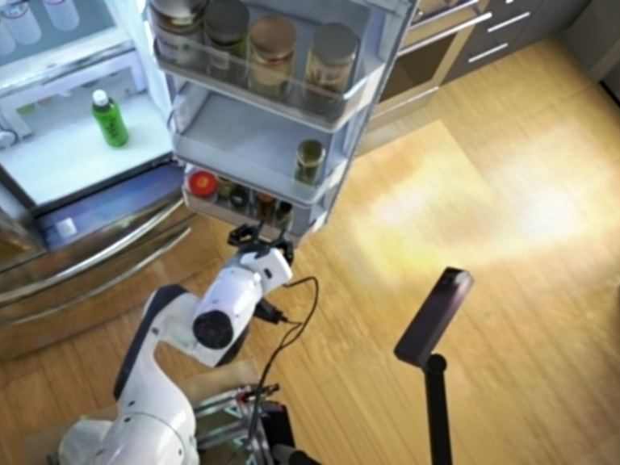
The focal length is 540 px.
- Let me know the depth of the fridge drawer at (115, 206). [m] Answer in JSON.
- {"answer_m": 1.42}
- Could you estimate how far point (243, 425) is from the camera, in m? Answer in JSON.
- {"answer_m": 1.36}
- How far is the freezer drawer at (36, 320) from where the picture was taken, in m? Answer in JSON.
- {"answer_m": 1.73}
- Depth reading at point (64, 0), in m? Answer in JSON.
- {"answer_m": 1.22}
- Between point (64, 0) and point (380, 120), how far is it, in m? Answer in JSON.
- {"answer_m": 1.53}
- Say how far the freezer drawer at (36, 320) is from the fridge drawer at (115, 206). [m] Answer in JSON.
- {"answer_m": 0.61}
